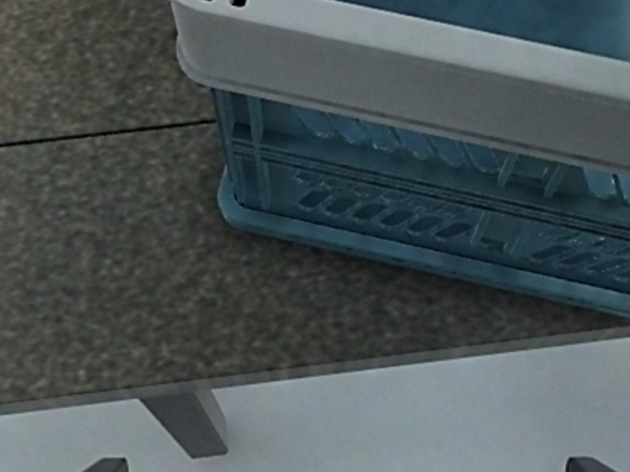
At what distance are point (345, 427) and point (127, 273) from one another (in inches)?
26.58

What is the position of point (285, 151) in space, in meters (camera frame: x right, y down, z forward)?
(-0.008, -0.023, 0.295)

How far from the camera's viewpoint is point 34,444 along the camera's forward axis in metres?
1.007

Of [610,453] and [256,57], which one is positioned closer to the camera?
[256,57]

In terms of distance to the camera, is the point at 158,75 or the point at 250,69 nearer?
the point at 250,69

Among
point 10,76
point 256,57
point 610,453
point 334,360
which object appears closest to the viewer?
point 256,57

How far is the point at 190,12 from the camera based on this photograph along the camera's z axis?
0.226 m

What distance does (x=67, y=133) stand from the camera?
0.377 meters

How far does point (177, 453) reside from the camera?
100.4cm

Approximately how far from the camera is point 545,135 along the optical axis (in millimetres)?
243

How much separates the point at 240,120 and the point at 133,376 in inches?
3.99

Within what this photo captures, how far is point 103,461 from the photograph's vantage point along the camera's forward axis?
4.61 inches

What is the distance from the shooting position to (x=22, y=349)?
13.94 inches

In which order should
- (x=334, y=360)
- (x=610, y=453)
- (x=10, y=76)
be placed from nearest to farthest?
(x=334, y=360), (x=10, y=76), (x=610, y=453)

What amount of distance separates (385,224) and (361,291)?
0.023 m

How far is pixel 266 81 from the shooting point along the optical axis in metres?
0.251

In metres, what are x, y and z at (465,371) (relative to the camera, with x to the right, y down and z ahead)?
(0.140, 0.126, 1.027)

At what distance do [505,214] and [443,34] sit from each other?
0.091 meters

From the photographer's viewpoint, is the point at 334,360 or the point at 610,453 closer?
the point at 334,360

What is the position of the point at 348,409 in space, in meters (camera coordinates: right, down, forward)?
(0.031, 0.159, 1.016)

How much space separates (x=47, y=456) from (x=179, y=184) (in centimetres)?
69.6

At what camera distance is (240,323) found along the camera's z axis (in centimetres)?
35.7

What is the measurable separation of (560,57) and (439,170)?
76mm
